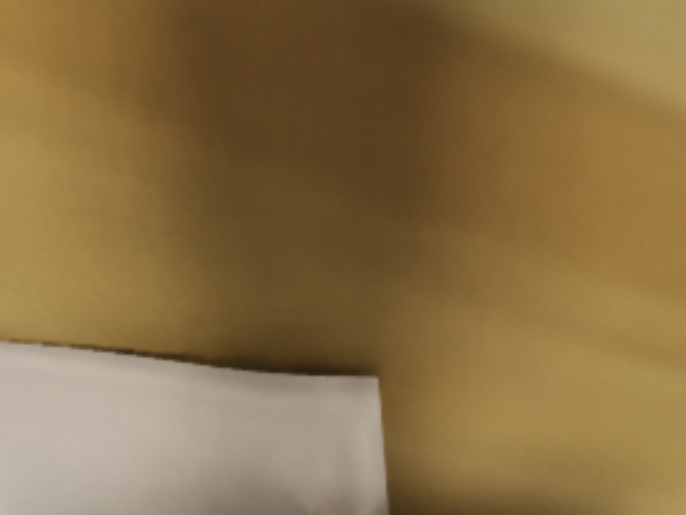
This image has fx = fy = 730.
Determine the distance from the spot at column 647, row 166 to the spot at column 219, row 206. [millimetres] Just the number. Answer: 50
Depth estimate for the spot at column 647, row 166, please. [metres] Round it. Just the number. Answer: 0.08
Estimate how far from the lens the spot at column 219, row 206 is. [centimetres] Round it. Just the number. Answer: 8
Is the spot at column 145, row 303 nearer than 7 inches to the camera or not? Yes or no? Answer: yes
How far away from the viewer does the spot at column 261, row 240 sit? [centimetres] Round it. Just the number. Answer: 9
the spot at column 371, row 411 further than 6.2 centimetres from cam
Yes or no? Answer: yes
